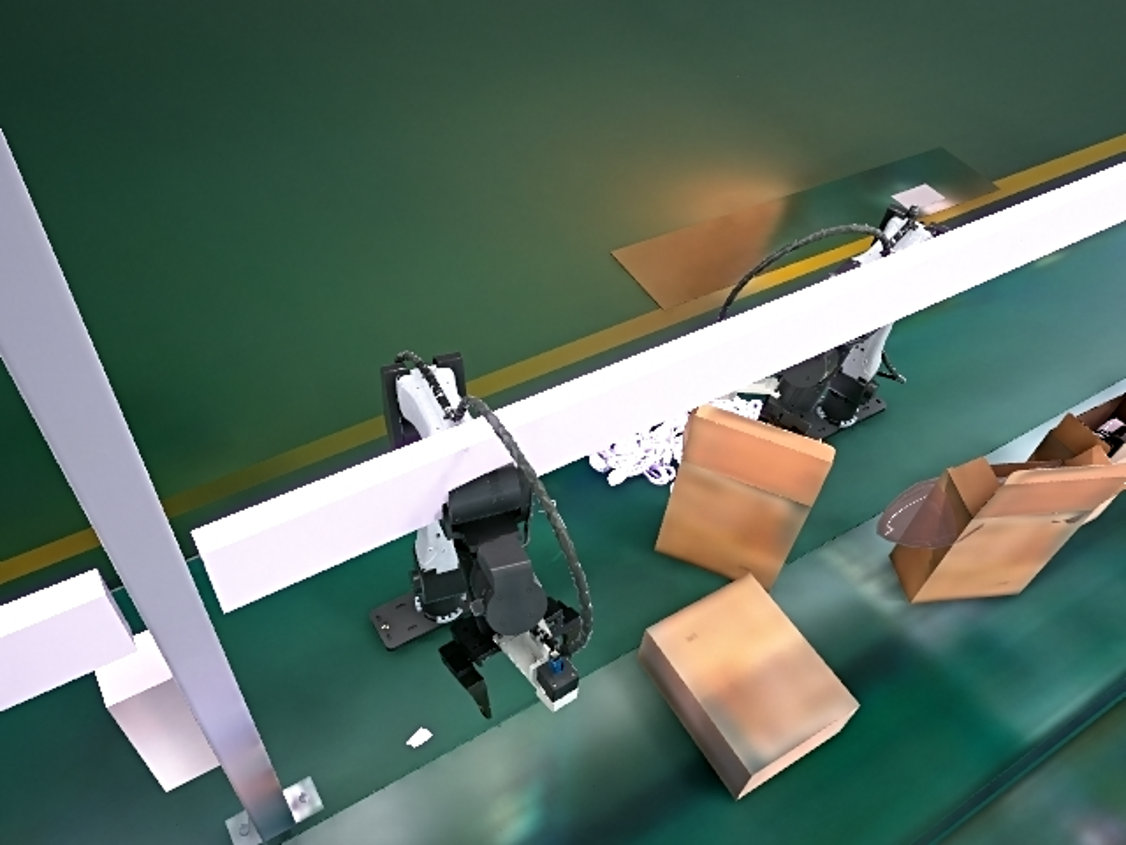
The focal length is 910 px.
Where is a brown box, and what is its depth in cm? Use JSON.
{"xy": [957, 569], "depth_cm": 135.8}
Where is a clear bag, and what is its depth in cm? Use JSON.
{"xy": [924, 525], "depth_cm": 132.3}
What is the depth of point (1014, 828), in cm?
120.8
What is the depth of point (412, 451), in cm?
78.0
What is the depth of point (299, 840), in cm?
112.9
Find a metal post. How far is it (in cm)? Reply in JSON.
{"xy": [58, 361], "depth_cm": 50.1}
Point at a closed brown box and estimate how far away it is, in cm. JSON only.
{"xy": [755, 720], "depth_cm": 118.5}
